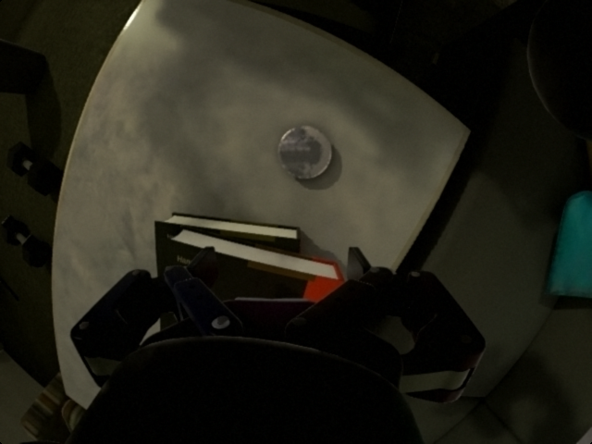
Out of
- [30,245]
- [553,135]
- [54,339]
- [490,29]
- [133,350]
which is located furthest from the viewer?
[54,339]

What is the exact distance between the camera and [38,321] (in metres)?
0.90

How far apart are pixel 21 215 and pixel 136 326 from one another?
4.840 feet

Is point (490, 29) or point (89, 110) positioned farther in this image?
point (490, 29)

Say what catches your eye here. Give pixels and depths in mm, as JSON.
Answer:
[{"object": "silver disc", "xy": [300, 161], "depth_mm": 291}, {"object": "dumbbell", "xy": [14, 236], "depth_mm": 676}, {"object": "black book", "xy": [281, 240], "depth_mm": 240}]

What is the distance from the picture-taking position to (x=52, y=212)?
0.75m

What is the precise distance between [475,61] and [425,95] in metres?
0.40

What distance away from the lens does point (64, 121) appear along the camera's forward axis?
2.175 ft

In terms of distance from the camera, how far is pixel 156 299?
0.11 m

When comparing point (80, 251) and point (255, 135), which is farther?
point (80, 251)

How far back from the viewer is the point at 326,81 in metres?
0.28

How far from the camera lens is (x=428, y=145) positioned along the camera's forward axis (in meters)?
0.30

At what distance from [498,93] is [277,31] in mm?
405

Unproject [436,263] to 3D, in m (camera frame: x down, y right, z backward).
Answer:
(0.069, 0.236, -0.380)

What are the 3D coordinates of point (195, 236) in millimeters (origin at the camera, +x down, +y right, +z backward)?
(13, -93, -223)

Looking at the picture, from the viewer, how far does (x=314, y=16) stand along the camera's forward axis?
1.410ft

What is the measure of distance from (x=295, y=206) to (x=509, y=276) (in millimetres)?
462

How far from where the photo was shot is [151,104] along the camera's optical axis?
0.928ft
